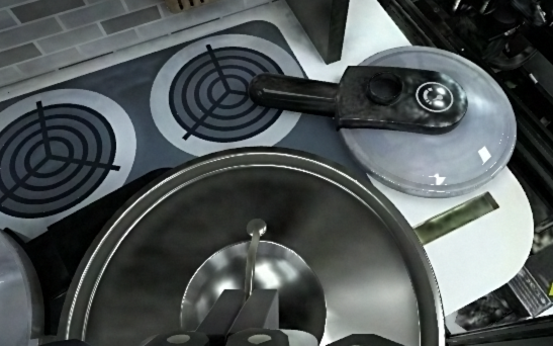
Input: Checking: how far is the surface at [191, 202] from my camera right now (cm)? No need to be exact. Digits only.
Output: 15
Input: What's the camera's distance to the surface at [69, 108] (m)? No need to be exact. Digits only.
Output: 0.30
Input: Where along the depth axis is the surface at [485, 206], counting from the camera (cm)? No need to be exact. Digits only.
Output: 26
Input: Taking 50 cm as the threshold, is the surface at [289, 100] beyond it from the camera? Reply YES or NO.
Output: NO
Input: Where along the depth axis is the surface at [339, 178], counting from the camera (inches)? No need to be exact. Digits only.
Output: 6
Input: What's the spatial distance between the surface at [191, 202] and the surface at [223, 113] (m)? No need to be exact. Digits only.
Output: 0.16
